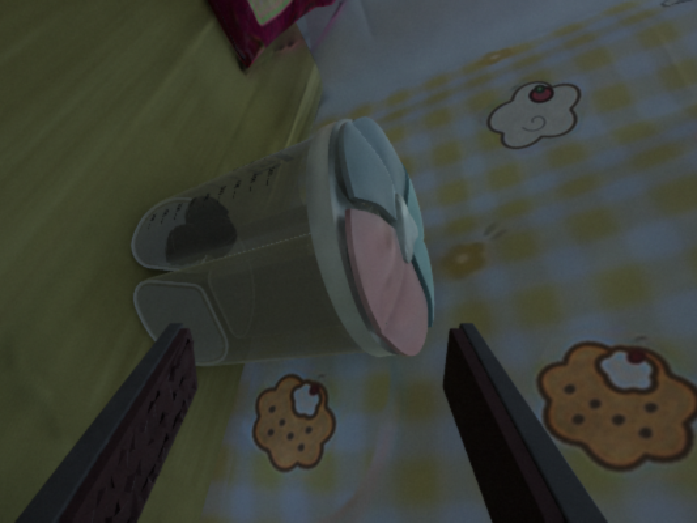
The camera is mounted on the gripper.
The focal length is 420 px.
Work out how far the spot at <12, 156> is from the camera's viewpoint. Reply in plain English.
The spot at <12, 156> sits about 20 cm away.
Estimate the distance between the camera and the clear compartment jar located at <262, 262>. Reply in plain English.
20 cm or so.
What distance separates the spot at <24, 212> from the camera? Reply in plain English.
It's about 20 cm away.
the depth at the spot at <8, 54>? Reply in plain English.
It's 21 cm away.
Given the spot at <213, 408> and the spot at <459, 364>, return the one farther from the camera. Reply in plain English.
The spot at <213, 408> is further.
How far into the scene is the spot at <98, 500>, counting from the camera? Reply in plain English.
Estimated at 7 cm.
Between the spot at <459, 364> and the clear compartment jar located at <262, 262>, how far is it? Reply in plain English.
It's about 13 cm.
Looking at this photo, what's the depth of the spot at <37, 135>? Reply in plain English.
The depth is 21 cm.
